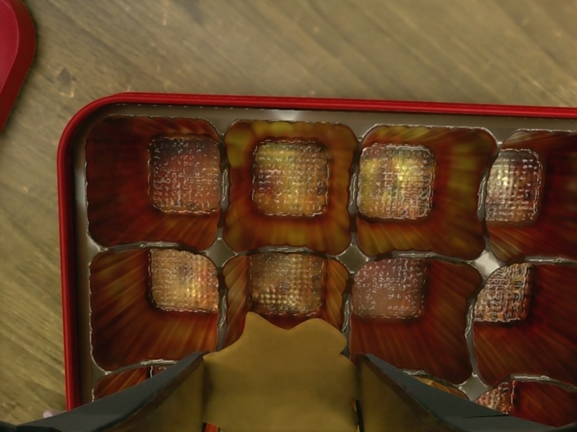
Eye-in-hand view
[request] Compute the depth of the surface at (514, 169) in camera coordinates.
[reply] 19.0 cm
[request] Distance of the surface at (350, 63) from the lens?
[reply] 19.2 cm
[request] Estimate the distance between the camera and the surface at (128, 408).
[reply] 7.7 cm
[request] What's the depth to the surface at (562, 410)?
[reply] 17.4 cm
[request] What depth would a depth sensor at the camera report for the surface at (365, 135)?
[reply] 14.4 cm
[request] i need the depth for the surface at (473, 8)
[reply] 18.8 cm
